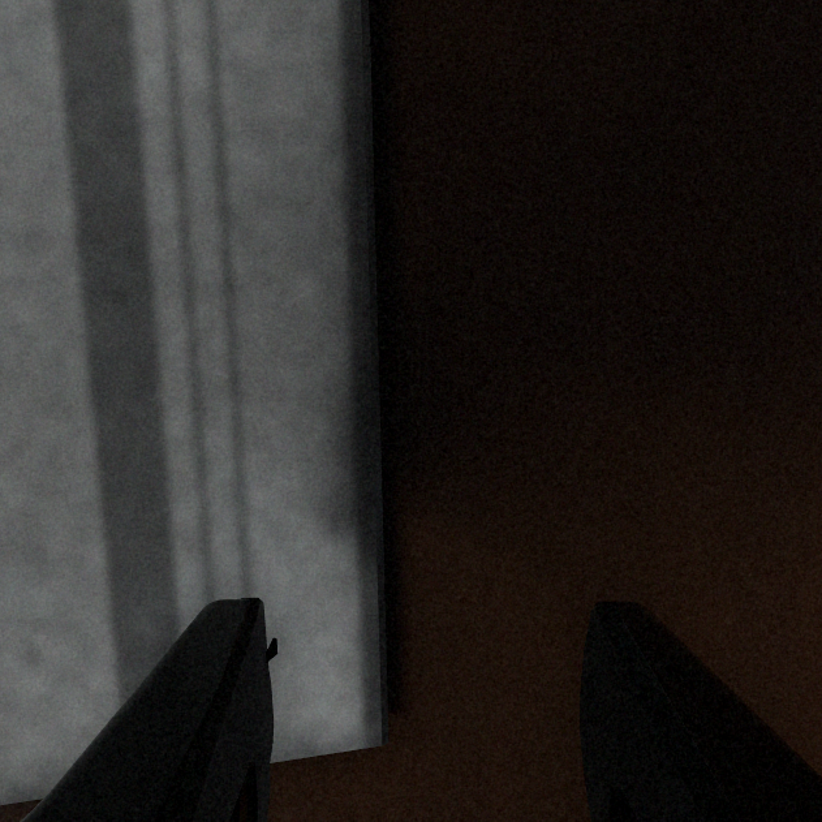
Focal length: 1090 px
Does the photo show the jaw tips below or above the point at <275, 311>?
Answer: The jaw tips appear below the point at <275, 311> in the photo.
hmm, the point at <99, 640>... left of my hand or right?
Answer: Confirmed: left.
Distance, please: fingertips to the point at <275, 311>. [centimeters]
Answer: 4 centimeters from the fingertips.
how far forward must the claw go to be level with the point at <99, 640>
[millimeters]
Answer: Roughly 13 millimeters ahead of the tips.
